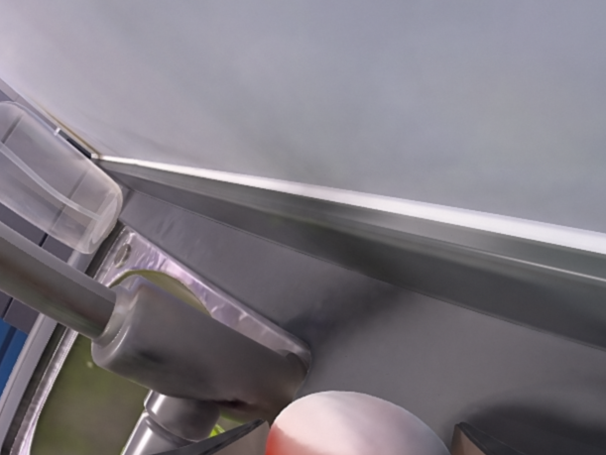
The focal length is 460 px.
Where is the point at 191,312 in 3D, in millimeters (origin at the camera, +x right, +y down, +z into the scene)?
(-50, 38, 201)

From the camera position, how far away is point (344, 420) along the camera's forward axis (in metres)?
0.095

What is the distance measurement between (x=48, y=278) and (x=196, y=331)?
68mm

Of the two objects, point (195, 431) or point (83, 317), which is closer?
point (83, 317)

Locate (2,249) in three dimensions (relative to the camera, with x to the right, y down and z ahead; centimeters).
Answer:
(-11.5, 0.8, 15.0)

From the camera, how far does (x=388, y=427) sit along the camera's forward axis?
0.092 metres

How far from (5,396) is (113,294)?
23.70 inches

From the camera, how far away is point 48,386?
539 millimetres

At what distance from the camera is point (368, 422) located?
94 mm

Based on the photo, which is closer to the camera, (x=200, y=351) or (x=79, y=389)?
(x=200, y=351)

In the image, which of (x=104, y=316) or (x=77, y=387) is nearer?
(x=104, y=316)

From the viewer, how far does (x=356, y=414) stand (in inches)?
3.80

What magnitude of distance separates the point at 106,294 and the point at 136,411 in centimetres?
51.7

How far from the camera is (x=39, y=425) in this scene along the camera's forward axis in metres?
0.522

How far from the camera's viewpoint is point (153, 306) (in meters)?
0.183

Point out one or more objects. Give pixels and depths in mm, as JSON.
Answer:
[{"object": "clear pump bottle", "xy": [61, 205], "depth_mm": 521}, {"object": "steel tap spout", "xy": [206, 355], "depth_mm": 195}]

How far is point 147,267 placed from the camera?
48.6 cm

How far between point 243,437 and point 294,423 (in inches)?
0.57
